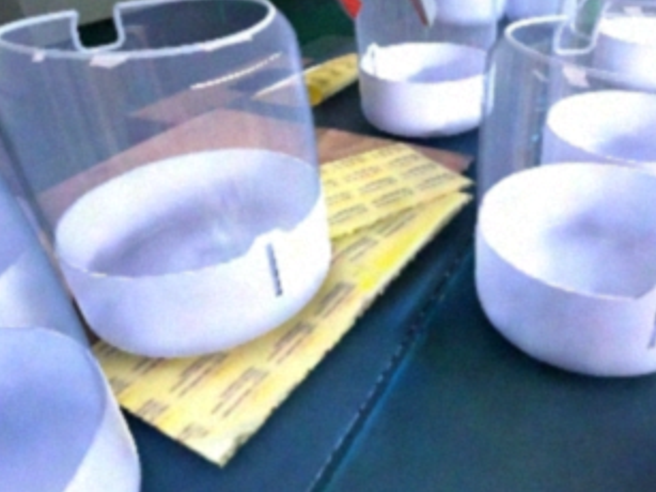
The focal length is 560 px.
Query: Verify: the spot at pixel (x=362, y=313) has smaller depth from the camera than the spot at pixel (x=460, y=469). (Y/N)
Result: N
Query: Estimate, in the real 3D scene, the distance from the yellow label sheet seen at (x=400, y=187) to the clear white container seen at (x=597, y=236). In cm, please. Reply in plain English.
Result: Around 28.1 centimeters, point to point.
Query: Estimate depth: the yellow label sheet seen at (x=400, y=187). In cm, please. Reply in plain English.
Result: About 54.0 centimeters from the camera.
Query: I need to know which is nearer the camera, the clear white container seen at (x=597, y=236) or the spot at pixel (x=199, y=358). Reply in plain English.
Result: I'd say the clear white container seen at (x=597, y=236).
